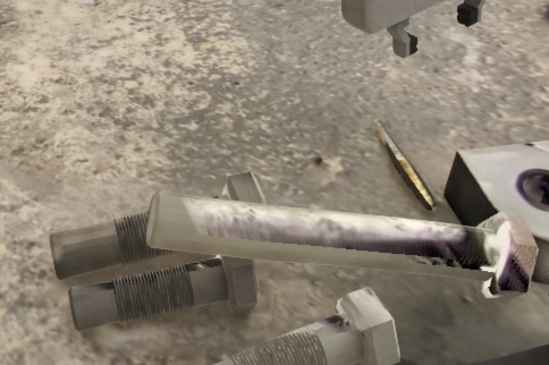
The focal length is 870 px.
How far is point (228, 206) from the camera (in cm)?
72.4
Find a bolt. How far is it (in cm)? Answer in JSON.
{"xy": [92, 305], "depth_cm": 74.5}
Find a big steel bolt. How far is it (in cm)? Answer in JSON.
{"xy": [498, 259], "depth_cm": 76.6}
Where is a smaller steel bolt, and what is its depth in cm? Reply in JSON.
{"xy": [96, 239], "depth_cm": 79.0}
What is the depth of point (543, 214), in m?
0.827
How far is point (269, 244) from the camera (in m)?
0.726
